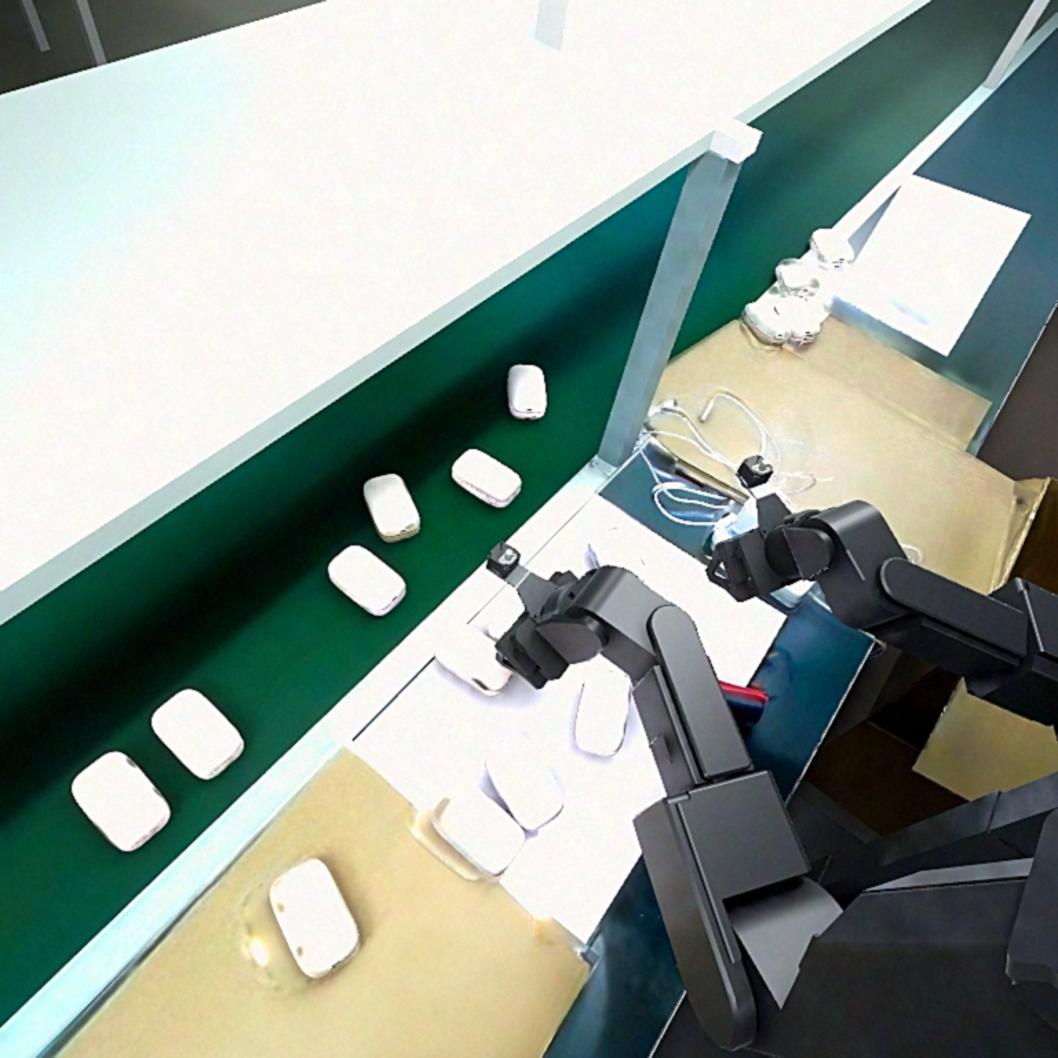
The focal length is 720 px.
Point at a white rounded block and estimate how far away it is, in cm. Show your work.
Pixel: (601, 693)
Edges: (595, 750), (611, 672)
Span in the image = sqrt((611 - 595)**2 + (750 - 672)**2) = 80 px
Real span ~ 9.2 cm
Depth = focal length * real span / span in the image = 720 * 9.2 / 80 = 82.8 cm
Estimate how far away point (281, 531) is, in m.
0.939
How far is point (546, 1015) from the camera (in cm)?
67.0
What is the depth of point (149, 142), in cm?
54.4
